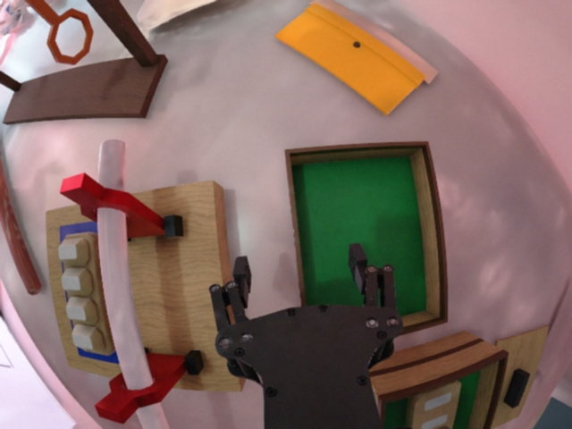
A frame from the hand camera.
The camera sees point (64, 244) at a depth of nineteen centimetres.
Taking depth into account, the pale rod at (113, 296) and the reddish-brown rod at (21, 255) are twenty-eight centimetres apart.
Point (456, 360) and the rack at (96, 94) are fifty-one centimetres apart.
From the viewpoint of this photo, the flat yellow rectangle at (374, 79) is twenty-six centimetres away.
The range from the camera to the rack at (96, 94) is twenty-five centimetres.
